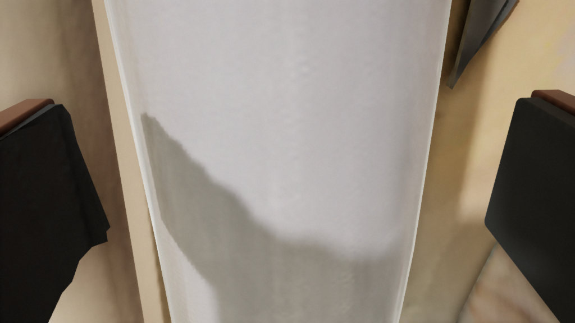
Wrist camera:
**What distance separates the spot at pixel (478, 263) from the camera? Round it. Spell it out.**
eighteen centimetres

**How far away from the viewer does the spot at pixel (22, 296) sit? Round it. Spell it out.**
five centimetres

**Where along the depth axis is the spot at pixel (119, 152), counting from the camera? Round it. Spell it out.**
fifteen centimetres

